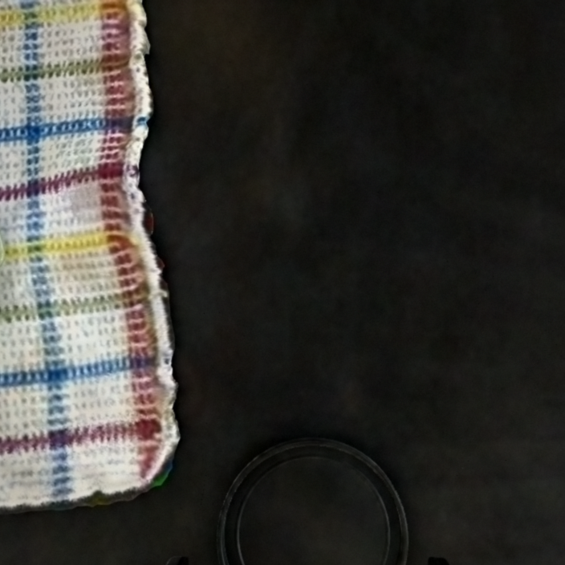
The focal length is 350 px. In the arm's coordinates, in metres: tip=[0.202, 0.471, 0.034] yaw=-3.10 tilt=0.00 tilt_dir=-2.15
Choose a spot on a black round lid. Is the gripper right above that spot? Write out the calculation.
Black round lid: pixel (299, 499)
Spot straight below the gripper: (305, 544)
Error right in the picture ~ -0.002 m
Error up in the picture ~ 0.018 m
Picture right, in the arm's axes = (cos(yaw), sin(yaw)) = (cos(-3.10), sin(-3.10)) = (-0.999, -0.042)
Picture up, in the arm's axes = (-sin(yaw), cos(yaw)) = (0.042, -0.999)
Move = error right * picture right + error up * picture up = -0.002 * (-0.999, -0.042) + 0.018 * (0.042, -0.999) = (0.003, -0.018) m
New position = tip + move = (0.202, 0.471) + (0.003, -0.018) = (0.205, 0.453) m
Distance to move = sqrt(0.003**2 + (-0.018)**2) = 0.018 m
Lined up (within 0.02 m)? 0.018 < 0.02, so yes
